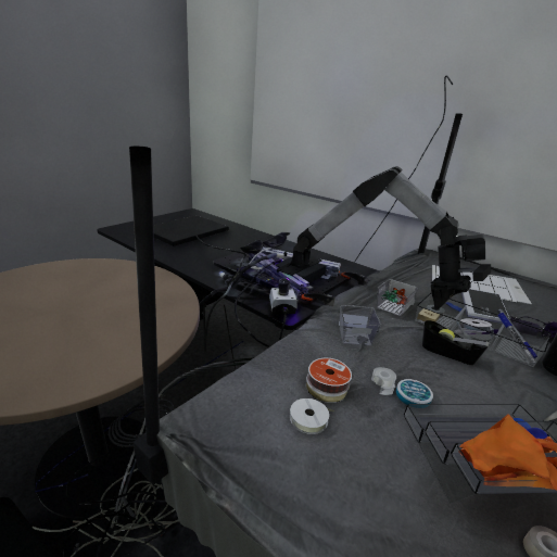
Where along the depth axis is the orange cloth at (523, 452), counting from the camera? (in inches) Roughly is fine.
23

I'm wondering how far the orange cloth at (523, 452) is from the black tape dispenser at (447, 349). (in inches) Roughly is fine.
17

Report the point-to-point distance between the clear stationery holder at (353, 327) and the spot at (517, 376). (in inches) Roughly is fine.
17

